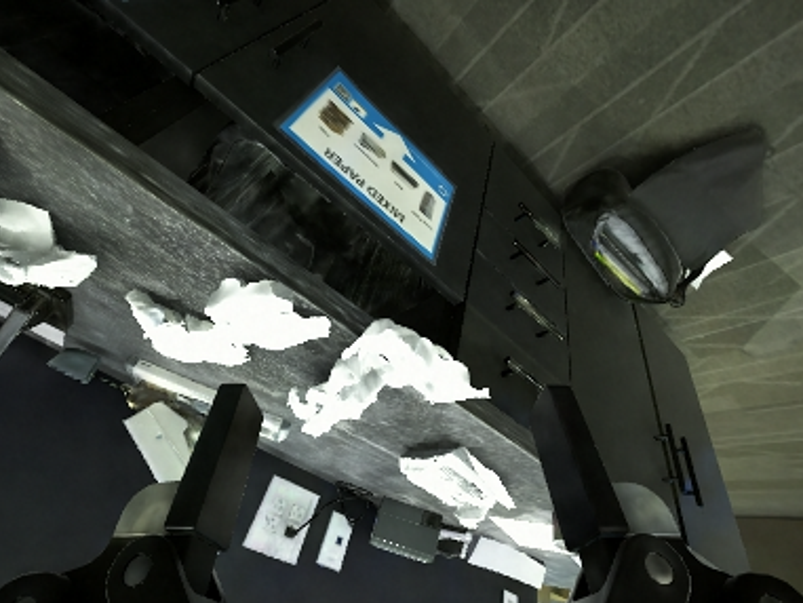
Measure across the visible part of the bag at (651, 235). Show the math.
Real size ~ 50.0 cm
Endpoints: (584, 254), (762, 204)
Apparent size = sqrt((762 - 584)**2 + (254 - 204)**2) = 185 px
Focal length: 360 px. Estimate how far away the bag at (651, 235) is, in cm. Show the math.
Depth = focal length * real size / apparent size = 360 * 50.0 / 185 = 97.3 cm
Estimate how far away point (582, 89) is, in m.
0.904
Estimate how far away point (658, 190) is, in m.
0.898
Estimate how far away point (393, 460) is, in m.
0.689
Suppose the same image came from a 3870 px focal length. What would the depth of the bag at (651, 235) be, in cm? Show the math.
Depth = focal length * real size / apparent size = 3870 * 50.0 / 185 = 1045.9 cm
